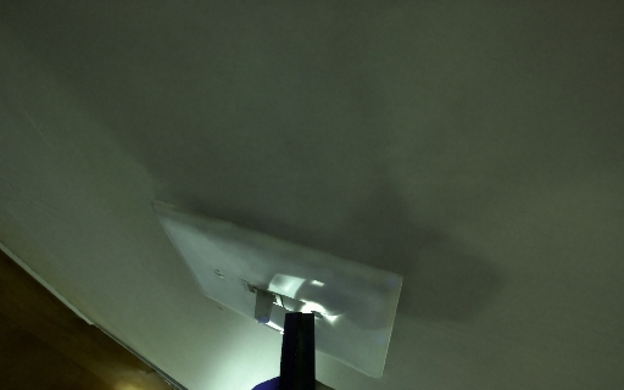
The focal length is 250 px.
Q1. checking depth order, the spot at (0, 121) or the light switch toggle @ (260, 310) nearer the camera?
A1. The light switch toggle @ (260, 310)

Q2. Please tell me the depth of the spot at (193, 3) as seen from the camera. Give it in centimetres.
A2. 6.0 cm

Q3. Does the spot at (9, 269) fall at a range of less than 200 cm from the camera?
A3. Yes

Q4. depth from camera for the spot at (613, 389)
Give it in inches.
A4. 2.7 in

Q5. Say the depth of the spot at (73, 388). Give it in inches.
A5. 49.7 in

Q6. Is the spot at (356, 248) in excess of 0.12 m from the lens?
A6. No

